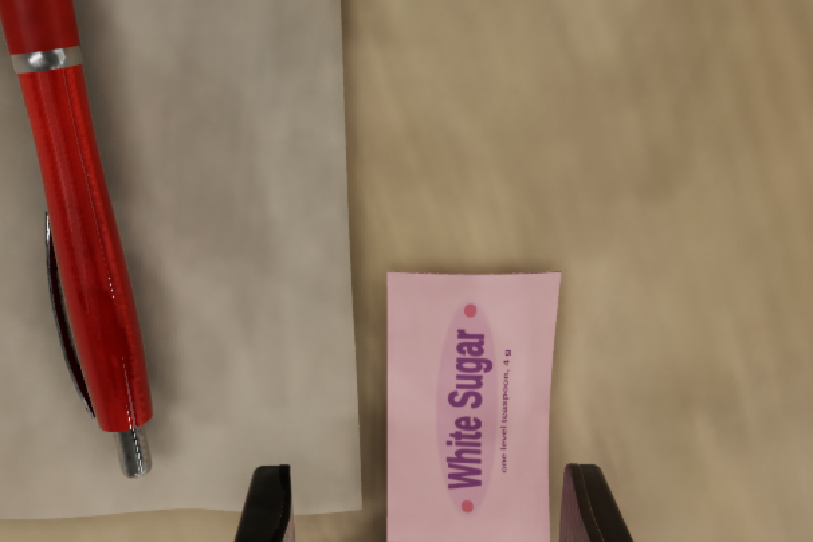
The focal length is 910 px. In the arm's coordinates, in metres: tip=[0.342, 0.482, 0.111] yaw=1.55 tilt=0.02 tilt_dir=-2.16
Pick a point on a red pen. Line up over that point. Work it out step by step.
Red pen: pixel (93, 239)
Going straight down, the gripper lands at: (422, 453)
Offset right in the picture ~ -0.062 m
Offset up in the picture ~ 0.050 m
Picture right, in the arm's axes = (cos(yaw), sin(yaw)) = (cos(1.55), sin(1.55)) = (0.021, 1.000)
Picture up, in the arm's axes = (-sin(yaw), cos(yaw)) = (-1.000, 0.021)
Move = offset right * picture right + offset up * picture up = -0.062 * (0.021, 1.000) + 0.050 * (-1.000, 0.021) = (-0.051, -0.061) m
New position = tip + move = (0.342, 0.482) + (-0.051, -0.061) = (0.291, 0.421) m
Length of the move = sqrt((-0.051)**2 + (-0.061)**2) = 0.080 m
Lined up already (within 0.02 m)? 0.080 >= 0.02, so no
